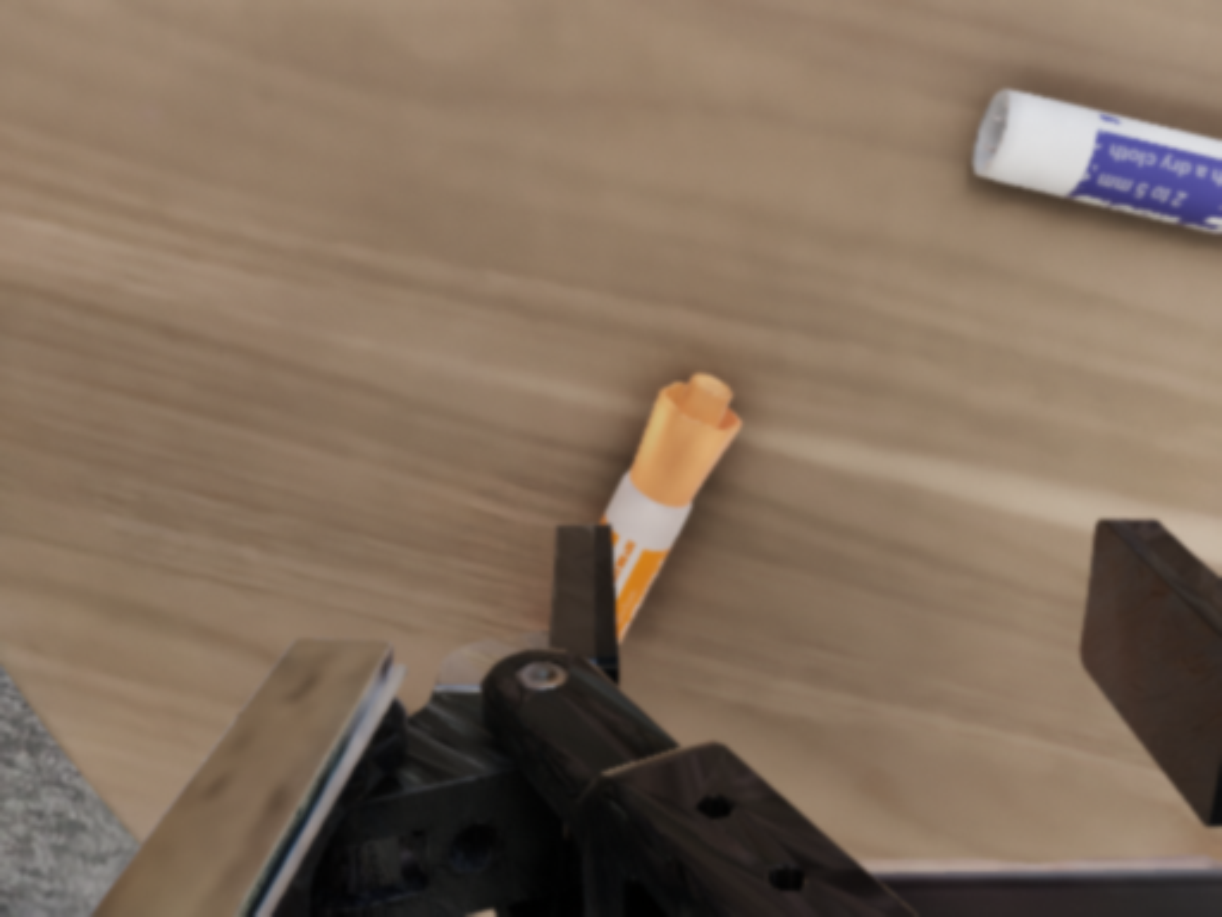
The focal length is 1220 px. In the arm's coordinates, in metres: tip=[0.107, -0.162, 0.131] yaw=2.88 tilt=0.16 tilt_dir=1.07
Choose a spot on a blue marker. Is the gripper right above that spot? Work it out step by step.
Blue marker: at (1063, 146)
Going straight down, the gripper lands at: (767, 281)
Gap right in the image ≈ 0.054 m
Gap up in the image ≈ 0.034 m
Image right, in the arm's axes = (cos(yaw), sin(yaw)) = (cos(2.88), sin(2.88)) = (-0.966, 0.259)
Image up, in the arm's axes = (-sin(yaw), cos(yaw)) = (-0.259, -0.966)
Move = gap right × image right + gap up × image up = 0.054 × (-0.966, 0.259) + 0.034 × (-0.259, -0.966) = (-0.061, -0.019) m
Target = tip + move = (0.107, -0.162) + (-0.061, -0.019) = (0.046, -0.181) m
Length of the move = √((-0.061)² + (-0.019)²) = 0.064 m
Lined up (within 0.02 m)? 0.064 ≥ 0.02, so no
